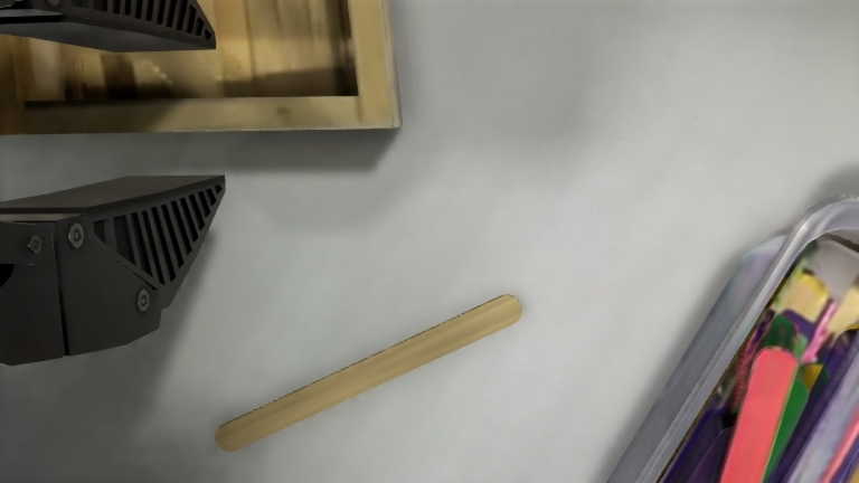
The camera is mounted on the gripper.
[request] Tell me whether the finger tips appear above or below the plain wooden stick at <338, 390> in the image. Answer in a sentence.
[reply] In the image, the finger tips are above the plain wooden stick at <338, 390>.
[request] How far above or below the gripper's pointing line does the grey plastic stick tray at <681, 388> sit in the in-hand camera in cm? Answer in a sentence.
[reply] In gripper coordinates, the vertical delta from the gripper's pointing axis to the grey plastic stick tray at <681, 388> is 7.8 centimeters down.
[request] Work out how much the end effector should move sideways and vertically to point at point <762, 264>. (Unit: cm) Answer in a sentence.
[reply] Depth aside, aligning with point <762, 264> needs a move of 15.7 centimeters to the right and 4.1 centimeters down.
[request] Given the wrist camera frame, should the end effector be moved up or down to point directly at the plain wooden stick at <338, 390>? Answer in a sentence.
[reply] In the wrist camera image, pointing straight at the plain wooden stick at <338, 390> requires the gripper to move down.
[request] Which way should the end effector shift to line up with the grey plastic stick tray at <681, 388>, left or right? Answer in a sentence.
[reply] From the hand's current position, the grey plastic stick tray at <681, 388> is to the right.
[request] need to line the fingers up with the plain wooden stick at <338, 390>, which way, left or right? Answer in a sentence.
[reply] From the hand's current position, the plain wooden stick at <338, 390> is to the right.
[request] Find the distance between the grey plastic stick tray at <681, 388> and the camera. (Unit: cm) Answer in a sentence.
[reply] The photo places the grey plastic stick tray at <681, 388> at a depth of 22.2 centimeters.
